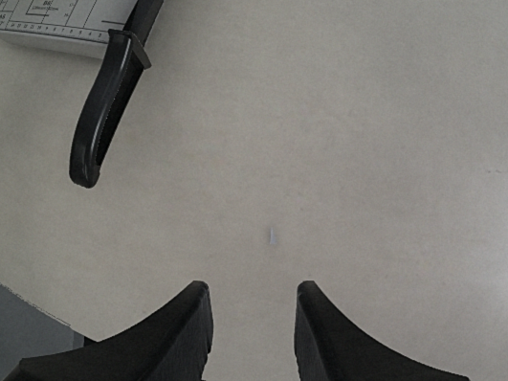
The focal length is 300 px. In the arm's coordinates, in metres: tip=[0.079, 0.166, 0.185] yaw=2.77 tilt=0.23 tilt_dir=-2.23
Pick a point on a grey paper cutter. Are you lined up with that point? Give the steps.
Grey paper cutter: pixel (77, 16)
Going straight down, the gripper lands at: (251, 237)
Gap right in the image ≈ -0.145 m
Gap up in the image ≈ 0.170 m
Image right, in the arm's axes = (cos(yaw), sin(yaw)) = (cos(2.77), sin(2.77)) = (-0.932, 0.363)
Image up, in the arm's axes = (-sin(yaw), cos(yaw)) = (-0.363, -0.932)
Move = gap right · image right + gap up · image up = -0.145 · (-0.932, 0.363) + 0.170 · (-0.363, -0.932) = (0.073, -0.211) m
Goal = tip + move = (0.079, 0.166) + (0.073, -0.211) = (0.152, -0.045) m
Length of the move = √(0.073² + (-0.211)²) = 0.223 m
Lined up (within 0.02 m)? 0.223 ≥ 0.02, so no
